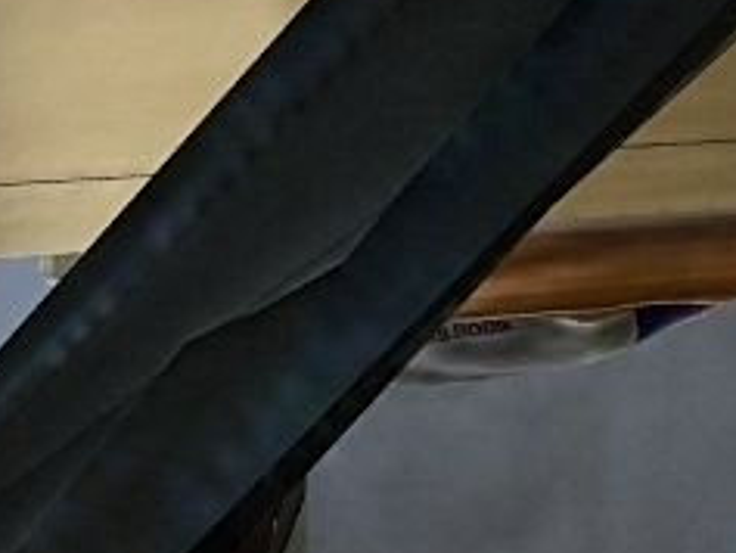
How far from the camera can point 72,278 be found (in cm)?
3.9

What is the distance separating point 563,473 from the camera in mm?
733

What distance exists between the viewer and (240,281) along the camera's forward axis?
38 millimetres

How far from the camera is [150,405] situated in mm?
39

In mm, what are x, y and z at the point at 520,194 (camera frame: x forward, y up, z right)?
(36, 2, 3)

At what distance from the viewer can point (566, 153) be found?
36 millimetres

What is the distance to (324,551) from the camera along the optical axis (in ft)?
2.378

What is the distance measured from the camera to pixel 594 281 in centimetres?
41.9

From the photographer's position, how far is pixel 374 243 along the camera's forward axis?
0.038m

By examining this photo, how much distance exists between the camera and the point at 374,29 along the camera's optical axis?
36 mm
